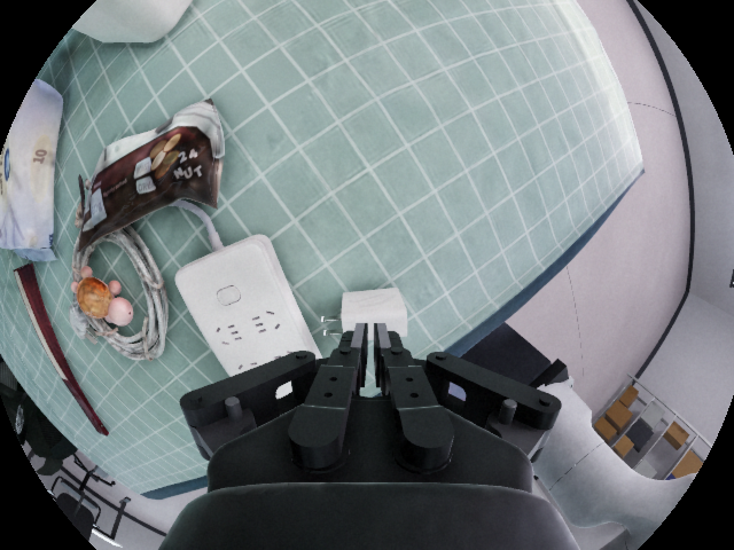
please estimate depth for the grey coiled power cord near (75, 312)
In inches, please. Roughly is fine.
7 in
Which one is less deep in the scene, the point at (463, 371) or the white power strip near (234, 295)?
the point at (463, 371)
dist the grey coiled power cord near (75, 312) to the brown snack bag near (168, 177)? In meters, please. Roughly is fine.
0.24 m
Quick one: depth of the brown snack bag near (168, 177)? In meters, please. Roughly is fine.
0.15 m
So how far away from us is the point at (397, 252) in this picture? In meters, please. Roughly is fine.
0.24 m
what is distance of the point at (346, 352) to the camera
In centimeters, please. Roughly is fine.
11 cm
